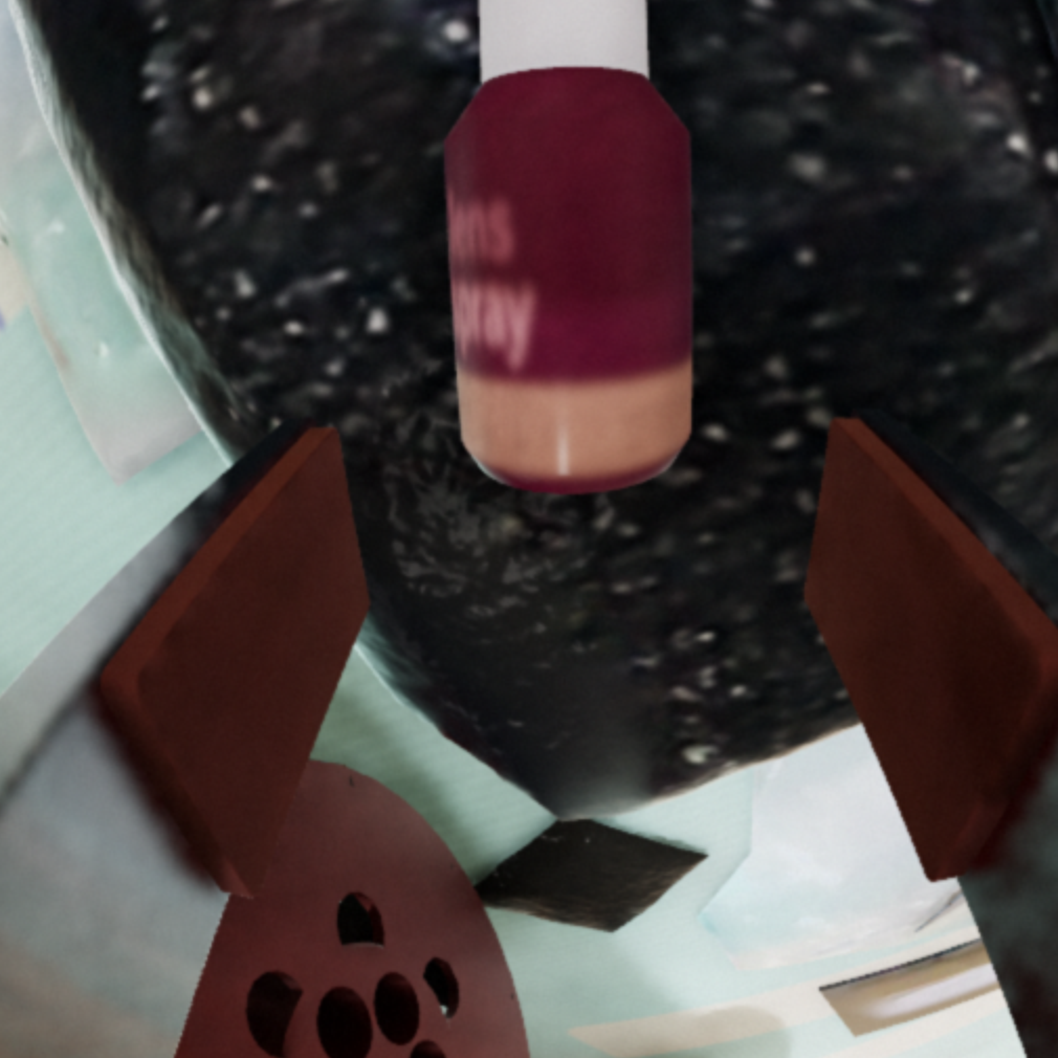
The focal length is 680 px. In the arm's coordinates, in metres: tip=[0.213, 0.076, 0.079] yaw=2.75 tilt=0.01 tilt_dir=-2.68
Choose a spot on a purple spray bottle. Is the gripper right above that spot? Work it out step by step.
Purple spray bottle: pixel (554, 371)
Where the gripper would land: (585, 490)
Offset right in the picture ≈ -0.003 m
Offset up in the picture ≈ 0.015 m
Picture right, in the arm's axes = (cos(yaw), sin(yaw)) = (cos(2.75), sin(2.75)) = (-0.924, 0.382)
Picture up, in the arm's axes = (-sin(yaw), cos(yaw)) = (-0.382, -0.924)
Move = offset right · picture right + offset up · picture up = -0.003 · (-0.924, 0.382) + 0.015 · (-0.382, -0.924) = (-0.003, -0.015) m
Goal = tip + move = (0.213, 0.076) + (-0.003, -0.015) = (0.210, 0.061) m
Length of the move = √((-0.003)² + (-0.015)²) = 0.015 m
Lined up (within 0.02 m)? 0.015 < 0.02, so yes
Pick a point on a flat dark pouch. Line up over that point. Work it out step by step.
Flat dark pouch: pixel (568, 878)
Where the gripper would land: (585, 490)
Offset right in the picture ≈ -0.008 m
Offset up in the picture ≈ -0.201 m
Picture right, in the arm's axes = (cos(yaw), sin(yaw)) = (cos(2.75), sin(2.75)) = (-0.924, 0.382)
Picture up, in the arm's axes = (-sin(yaw), cos(yaw)) = (-0.382, -0.924)
Move = offset right · picture right + offset up · picture up = -0.008 · (-0.924, 0.382) + (-0.201) · (-0.382, -0.924) = (0.084, 0.183) m
Goal = tip + move = (0.213, 0.076) + (0.084, 0.183) = (0.297, 0.259) m
Length of the move = √(0.084² + 0.183²) = 0.201 m
Lined up before moving (within 0.02 m)? 0.201 ≥ 0.02, so no
